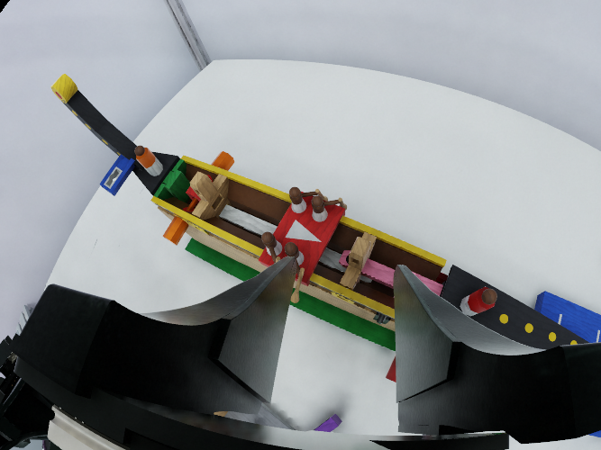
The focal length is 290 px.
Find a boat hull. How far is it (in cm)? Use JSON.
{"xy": [254, 245], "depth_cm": 22.1}
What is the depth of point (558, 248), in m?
0.273
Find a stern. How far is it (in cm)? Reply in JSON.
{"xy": [153, 164], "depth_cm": 21.9}
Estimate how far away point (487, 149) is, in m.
0.336
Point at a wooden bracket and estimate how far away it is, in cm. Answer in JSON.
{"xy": [208, 195], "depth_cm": 22.1}
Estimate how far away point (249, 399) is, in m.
0.091
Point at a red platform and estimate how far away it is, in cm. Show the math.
Location: (319, 215)
Endpoints: (275, 228), (323, 253)
Span in the image = sqrt((323 - 275)^2 + (253 - 228)^2) = 54 px
Physical span: about 4.1 cm
Distance from the camera = focal length * physical span / span in the image = 290 * 4.1 / 54 = 22.0 cm
